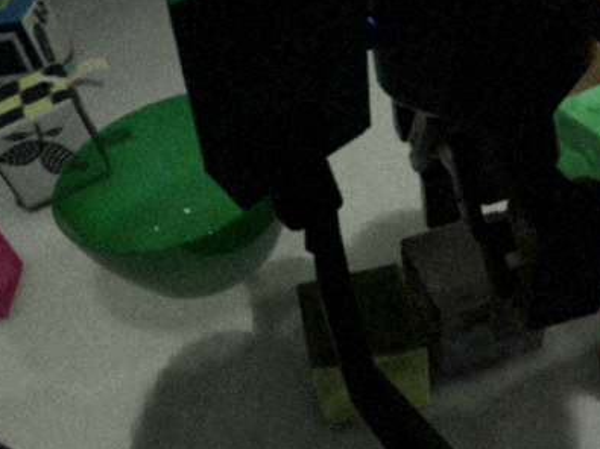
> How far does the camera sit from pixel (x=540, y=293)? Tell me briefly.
Pixel (x=540, y=293) appears at a camera distance of 20.5 centimeters.
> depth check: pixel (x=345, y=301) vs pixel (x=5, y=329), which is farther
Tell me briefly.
Between pixel (x=345, y=301) and pixel (x=5, y=329), the object deeper in the scene is pixel (x=5, y=329).
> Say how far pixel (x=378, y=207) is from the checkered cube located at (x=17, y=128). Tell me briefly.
The 3D distance between pixel (x=378, y=207) and the checkered cube located at (x=17, y=128) comes to 27.9 centimeters.
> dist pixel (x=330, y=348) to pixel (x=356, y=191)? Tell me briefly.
The direct distance between pixel (x=330, y=348) and pixel (x=356, y=191) works out to 17.4 centimeters.
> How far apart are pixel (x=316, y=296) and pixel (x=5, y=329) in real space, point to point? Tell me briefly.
The distance of pixel (x=316, y=296) from pixel (x=5, y=329) is about 23.6 centimeters.
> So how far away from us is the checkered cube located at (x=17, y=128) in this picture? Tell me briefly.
In this image, the depth of the checkered cube located at (x=17, y=128) is roughly 44.6 centimeters.
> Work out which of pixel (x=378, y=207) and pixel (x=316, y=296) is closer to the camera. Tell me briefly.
Comparing pixel (x=378, y=207) and pixel (x=316, y=296), the smaller distance from the camera belongs to pixel (x=316, y=296).
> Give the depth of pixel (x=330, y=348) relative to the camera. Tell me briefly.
The camera sees pixel (x=330, y=348) at a depth of 28.4 centimeters.
